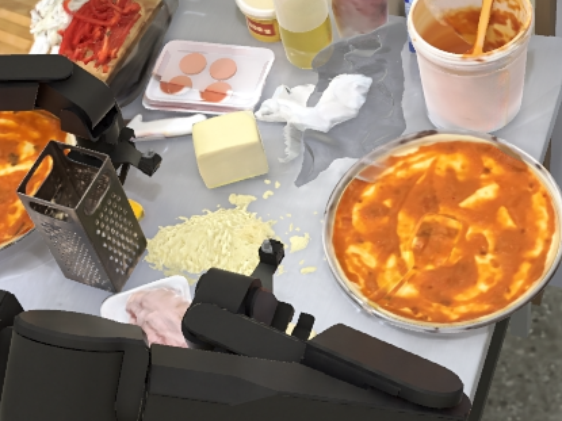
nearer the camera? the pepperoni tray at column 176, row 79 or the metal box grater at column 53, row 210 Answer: the metal box grater
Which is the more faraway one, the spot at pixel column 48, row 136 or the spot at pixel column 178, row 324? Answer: the spot at pixel column 48, row 136
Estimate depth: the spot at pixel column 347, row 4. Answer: 1.82 m
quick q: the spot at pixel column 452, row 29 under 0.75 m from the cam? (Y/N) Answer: N
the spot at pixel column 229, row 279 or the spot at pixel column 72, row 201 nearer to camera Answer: the spot at pixel column 229, row 279
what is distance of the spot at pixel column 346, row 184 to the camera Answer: 1.71 m
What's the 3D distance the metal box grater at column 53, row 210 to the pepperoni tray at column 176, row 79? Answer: 0.36 m
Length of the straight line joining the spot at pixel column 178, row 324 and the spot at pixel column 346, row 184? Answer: 0.33 m
